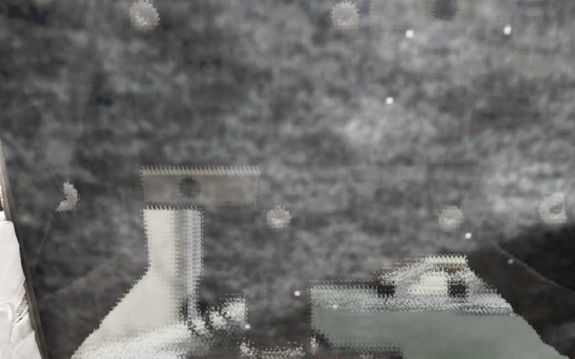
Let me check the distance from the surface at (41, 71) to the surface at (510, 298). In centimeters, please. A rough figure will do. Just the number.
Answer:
6
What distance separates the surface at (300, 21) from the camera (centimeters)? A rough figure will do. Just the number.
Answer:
6
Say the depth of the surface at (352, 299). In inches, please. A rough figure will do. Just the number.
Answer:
3
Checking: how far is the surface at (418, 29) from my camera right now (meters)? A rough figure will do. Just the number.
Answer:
0.06
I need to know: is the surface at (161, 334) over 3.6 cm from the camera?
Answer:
yes
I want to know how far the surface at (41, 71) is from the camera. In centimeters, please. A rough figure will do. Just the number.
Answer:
6
